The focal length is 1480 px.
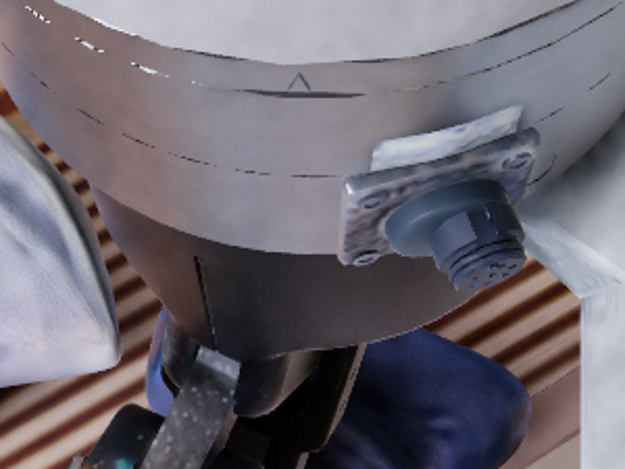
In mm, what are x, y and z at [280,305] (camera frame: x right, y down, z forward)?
(-5, 10, 208)

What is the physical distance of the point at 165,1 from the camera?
125 mm

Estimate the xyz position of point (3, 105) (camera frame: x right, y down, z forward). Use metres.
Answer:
(-0.088, -0.037, 0.419)

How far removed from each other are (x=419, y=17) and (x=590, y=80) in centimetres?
3.4

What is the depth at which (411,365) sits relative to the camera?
349 mm

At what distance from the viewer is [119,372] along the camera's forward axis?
387 millimetres

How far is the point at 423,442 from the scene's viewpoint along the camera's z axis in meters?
0.34

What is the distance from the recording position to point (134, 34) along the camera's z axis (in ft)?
0.43

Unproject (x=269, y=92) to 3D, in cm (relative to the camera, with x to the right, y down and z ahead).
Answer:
(-0.4, -1.3, 13.6)

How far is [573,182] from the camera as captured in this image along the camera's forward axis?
0.18 metres

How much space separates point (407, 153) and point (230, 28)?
0.03 m

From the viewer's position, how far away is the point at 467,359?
0.35m

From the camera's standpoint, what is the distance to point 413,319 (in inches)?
8.67

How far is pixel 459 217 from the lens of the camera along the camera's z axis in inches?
6.19

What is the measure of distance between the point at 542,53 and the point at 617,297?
43 millimetres
